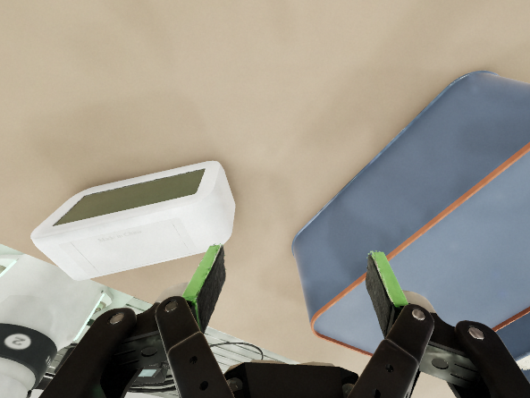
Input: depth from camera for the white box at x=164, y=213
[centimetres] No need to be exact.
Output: It's 17 cm away.
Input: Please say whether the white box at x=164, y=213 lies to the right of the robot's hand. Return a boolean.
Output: False
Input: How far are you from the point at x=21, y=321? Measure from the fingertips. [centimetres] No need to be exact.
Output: Estimated at 43 cm.
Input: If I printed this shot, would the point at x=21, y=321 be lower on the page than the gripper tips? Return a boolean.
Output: True.
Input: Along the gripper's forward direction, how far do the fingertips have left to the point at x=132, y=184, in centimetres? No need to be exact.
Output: Close to 6 cm.
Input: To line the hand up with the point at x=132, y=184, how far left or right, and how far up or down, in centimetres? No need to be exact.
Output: The move is 14 cm left and 2 cm up.
